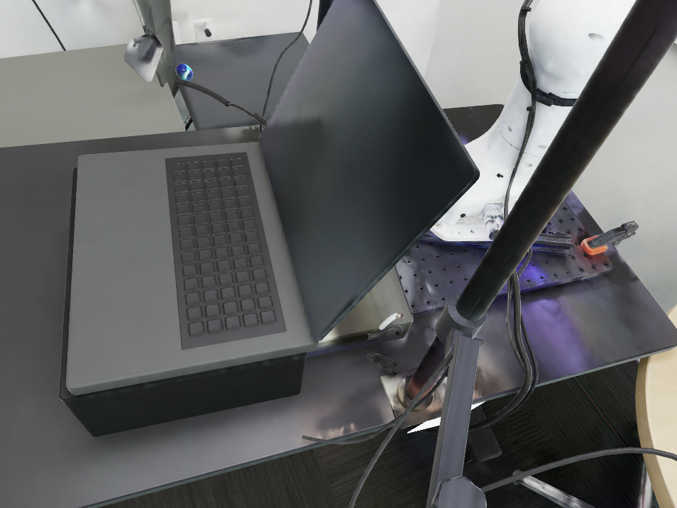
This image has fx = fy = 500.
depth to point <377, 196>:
0.47 meters
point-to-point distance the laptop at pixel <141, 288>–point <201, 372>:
0.12 meters
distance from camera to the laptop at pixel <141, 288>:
0.55 meters
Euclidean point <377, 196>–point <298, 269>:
0.15 meters
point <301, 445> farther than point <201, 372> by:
0.08 meters
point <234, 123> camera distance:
1.43 meters
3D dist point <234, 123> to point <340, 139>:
0.97 meters
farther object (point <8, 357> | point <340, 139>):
point <8, 357>
